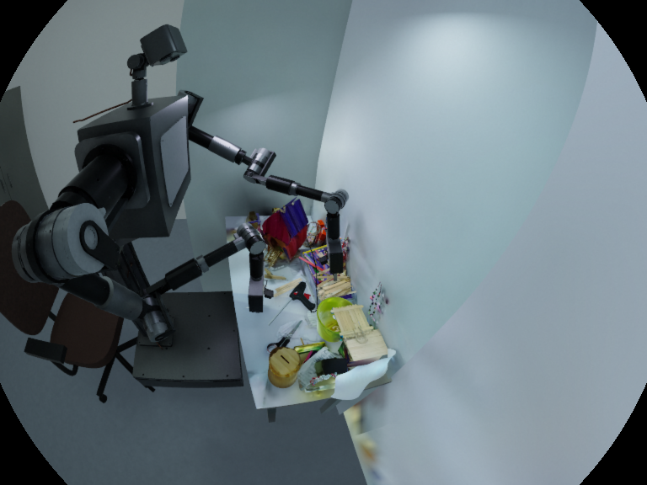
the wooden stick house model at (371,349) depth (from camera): 691 mm
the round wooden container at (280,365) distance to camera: 596 mm
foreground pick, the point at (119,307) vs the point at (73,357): the point at (119,307)
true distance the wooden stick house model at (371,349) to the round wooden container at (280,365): 279 mm
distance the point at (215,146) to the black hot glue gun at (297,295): 643 mm
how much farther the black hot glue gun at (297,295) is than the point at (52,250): 759 mm
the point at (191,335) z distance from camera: 1002 mm
